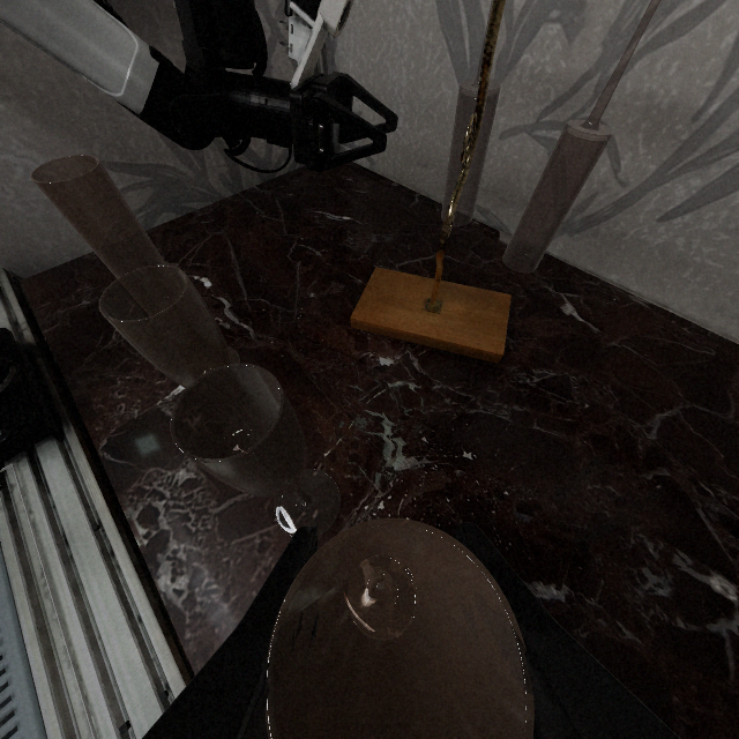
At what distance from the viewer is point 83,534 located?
0.310 m

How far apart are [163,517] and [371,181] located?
725 mm

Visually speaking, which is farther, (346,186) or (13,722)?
(346,186)

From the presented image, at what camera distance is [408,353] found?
1.412 ft

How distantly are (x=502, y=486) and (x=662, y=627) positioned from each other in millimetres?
157

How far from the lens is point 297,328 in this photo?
460 millimetres

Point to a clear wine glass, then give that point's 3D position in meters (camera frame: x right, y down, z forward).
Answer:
(566,169), at (0.185, -0.189, 0.295)

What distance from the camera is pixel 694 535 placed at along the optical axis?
302 millimetres

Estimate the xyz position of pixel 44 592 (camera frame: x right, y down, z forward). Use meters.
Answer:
(-0.295, 0.203, 0.284)

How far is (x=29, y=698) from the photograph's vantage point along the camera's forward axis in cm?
24.4

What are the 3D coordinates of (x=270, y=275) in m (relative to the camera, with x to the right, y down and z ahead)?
(-0.167, -0.159, 0.528)

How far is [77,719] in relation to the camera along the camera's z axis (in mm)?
238

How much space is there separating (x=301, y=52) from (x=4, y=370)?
0.485 m

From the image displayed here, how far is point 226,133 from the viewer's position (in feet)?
1.133

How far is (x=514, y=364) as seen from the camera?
0.417 metres

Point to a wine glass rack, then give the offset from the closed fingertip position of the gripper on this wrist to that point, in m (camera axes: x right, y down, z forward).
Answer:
(435, 319), offset (0.088, -0.122, 0.343)

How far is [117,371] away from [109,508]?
18.5cm

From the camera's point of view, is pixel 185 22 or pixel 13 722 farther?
pixel 185 22
